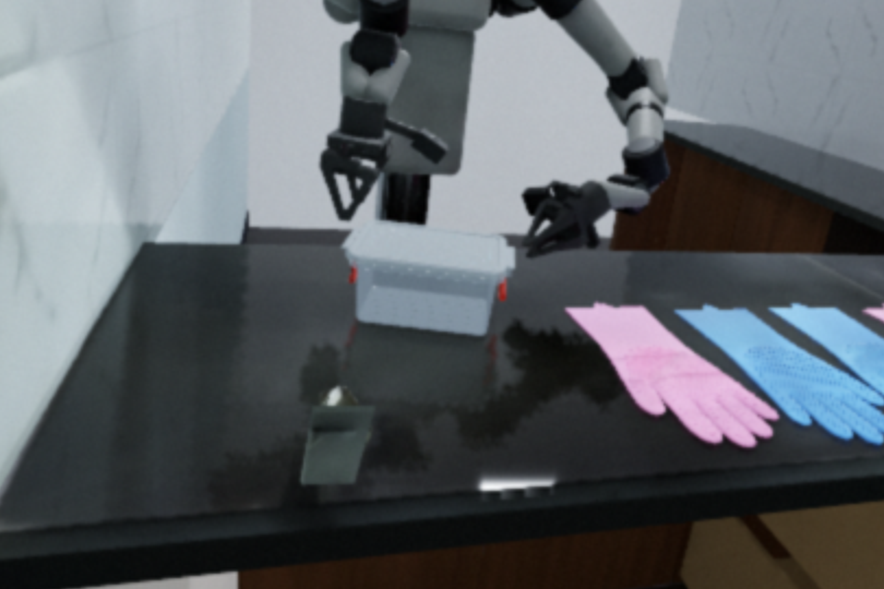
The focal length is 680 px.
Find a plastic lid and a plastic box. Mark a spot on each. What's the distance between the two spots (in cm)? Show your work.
Plastic lid: at (383, 243), depth ≈ 86.9 cm
Plastic box: at (391, 286), depth ≈ 83.6 cm
Offset across the image ≈ 5.5 cm
Depth offset = 86.9 - 83.6 = 3.3 cm
Total distance = √(offset across the image² + depth offset²) = √(5.5² + 3.3²) = 6.4 cm
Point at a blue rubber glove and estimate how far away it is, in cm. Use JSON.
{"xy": [843, 341], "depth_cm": 97.3}
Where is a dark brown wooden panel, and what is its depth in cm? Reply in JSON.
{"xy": [699, 212], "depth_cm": 258.5}
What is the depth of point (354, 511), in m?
0.544
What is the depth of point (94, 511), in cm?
51.1
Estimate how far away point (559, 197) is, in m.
0.990
